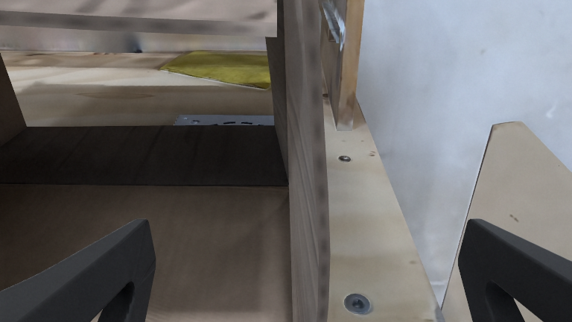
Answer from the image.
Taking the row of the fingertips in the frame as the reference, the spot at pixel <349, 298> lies below it.
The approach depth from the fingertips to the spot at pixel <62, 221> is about 20.4 centimeters.
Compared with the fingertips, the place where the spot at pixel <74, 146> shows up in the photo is higher.
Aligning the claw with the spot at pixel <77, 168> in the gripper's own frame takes 20.5 centimeters to the left and 14.9 centimeters down.
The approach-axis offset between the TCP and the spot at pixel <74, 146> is 31.9 centimeters.
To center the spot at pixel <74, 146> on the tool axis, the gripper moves 22.3 centimeters to the left and 14.6 centimeters down.
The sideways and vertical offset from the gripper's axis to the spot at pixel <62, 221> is 18.7 centimeters to the left and 15.2 centimeters down.
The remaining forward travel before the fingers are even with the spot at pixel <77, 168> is 28.0 centimeters.
